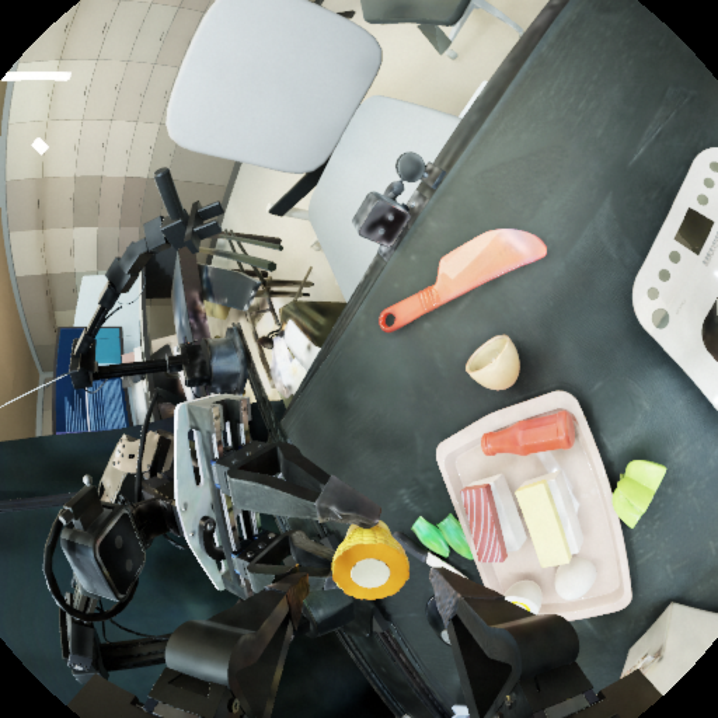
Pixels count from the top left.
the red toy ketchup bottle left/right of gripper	right
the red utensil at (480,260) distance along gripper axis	12.1 centimeters
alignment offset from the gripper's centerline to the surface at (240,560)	8.1 centimeters to the left; 2.6 centimeters down
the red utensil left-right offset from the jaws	10.0 centimeters to the right
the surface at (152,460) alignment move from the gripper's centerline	16.0 centimeters to the left; 2.8 centimeters up
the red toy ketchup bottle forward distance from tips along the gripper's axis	8.0 centimeters
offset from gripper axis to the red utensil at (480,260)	10.0 centimeters to the right; 19.2 centimeters up
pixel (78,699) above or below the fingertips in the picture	below
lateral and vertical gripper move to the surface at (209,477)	9.4 centimeters to the left; 3.2 centimeters up
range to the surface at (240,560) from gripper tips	9.5 centimeters
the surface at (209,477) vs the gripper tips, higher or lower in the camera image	higher
